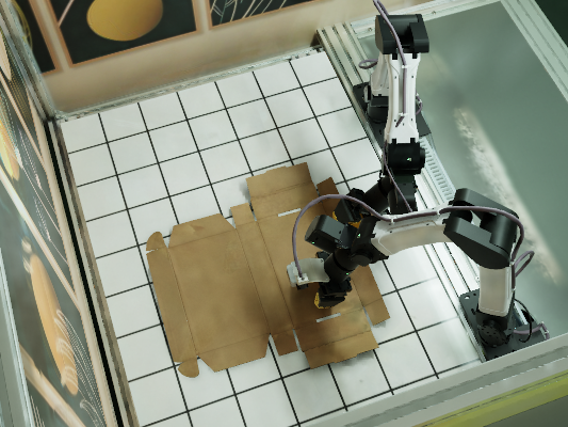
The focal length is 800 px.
(1) Which has the lower depth value, the surface at (313, 26) or the brown unfolded cardboard box located at (237, 316)?
Solution: the brown unfolded cardboard box located at (237, 316)
(2) Which has the lower depth value, the surface at (162, 52) or the surface at (313, 392)?
Solution: the surface at (313, 392)
(3) Which has the lower depth value, the surface at (364, 248) or the surface at (349, 295)?
Solution: the surface at (364, 248)
(4) What depth would a depth sensor at the camera report for the surface at (356, 91) in meters?
Solution: 1.98 m
(5) Estimate the camera's range to the surface at (183, 141). Measure in meters.
Solution: 1.93 m
(6) Checking: how far is the brown unfolded cardboard box located at (237, 316) from the surface at (183, 141) in meters?
Solution: 0.48 m
